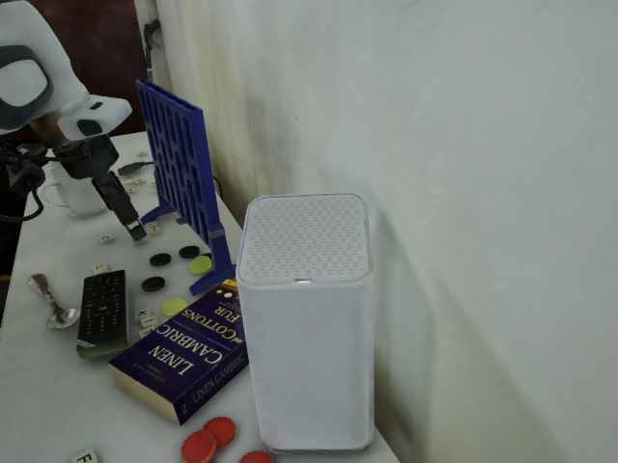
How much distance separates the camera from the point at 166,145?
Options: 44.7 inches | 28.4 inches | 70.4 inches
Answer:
28.4 inches
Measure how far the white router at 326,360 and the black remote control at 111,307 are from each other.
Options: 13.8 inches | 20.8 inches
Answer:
13.8 inches
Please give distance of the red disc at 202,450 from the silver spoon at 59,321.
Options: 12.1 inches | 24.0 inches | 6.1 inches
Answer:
12.1 inches
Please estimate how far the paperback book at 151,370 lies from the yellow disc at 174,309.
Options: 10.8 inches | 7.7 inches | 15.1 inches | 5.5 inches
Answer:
5.5 inches
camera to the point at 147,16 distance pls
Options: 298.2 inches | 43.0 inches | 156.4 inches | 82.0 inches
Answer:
82.0 inches
